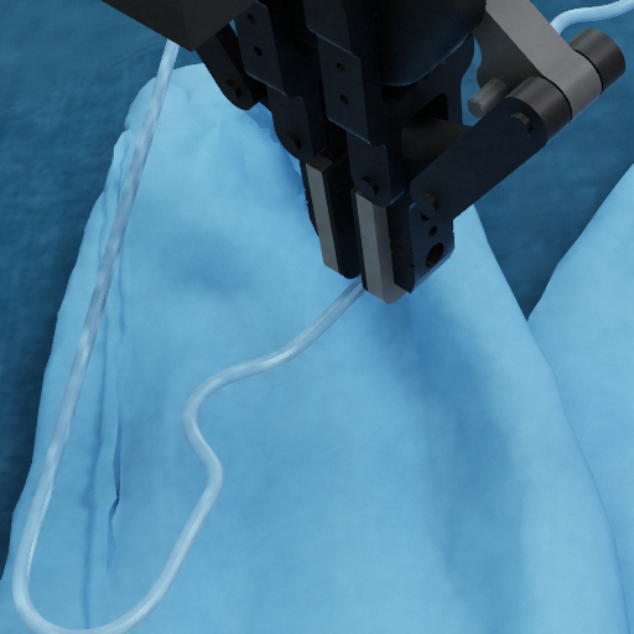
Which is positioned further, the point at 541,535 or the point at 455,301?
the point at 455,301

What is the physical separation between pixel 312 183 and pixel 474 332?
4.33 inches

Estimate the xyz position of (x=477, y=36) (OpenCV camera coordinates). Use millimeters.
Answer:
(31, -55, 413)

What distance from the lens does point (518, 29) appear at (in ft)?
1.33

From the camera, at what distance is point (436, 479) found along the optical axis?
578 millimetres

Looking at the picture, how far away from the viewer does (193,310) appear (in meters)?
0.64

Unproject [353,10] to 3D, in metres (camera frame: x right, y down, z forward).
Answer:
(0.007, -0.060, 0.413)

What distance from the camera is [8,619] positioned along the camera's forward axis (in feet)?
1.85

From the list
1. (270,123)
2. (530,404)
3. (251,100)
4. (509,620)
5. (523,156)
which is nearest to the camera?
(523,156)

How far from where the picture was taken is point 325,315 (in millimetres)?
494

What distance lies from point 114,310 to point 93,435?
0.05 metres

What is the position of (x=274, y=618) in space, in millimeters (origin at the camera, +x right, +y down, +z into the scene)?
(-11, 79, 560)

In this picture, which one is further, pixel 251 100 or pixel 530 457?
pixel 530 457

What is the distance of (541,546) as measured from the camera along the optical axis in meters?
0.53

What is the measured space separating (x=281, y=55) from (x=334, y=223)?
5.4 cm

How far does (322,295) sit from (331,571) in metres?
0.10

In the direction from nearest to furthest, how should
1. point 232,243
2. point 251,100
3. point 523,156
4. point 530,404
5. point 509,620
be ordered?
point 523,156 → point 251,100 → point 509,620 → point 530,404 → point 232,243

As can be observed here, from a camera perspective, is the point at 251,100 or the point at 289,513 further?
the point at 289,513

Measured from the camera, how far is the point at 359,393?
603mm

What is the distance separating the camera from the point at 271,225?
0.64 meters

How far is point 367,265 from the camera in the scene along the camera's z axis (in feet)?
1.61

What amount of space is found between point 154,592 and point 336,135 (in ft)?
0.36

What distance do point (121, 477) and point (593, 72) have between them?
24.3 cm
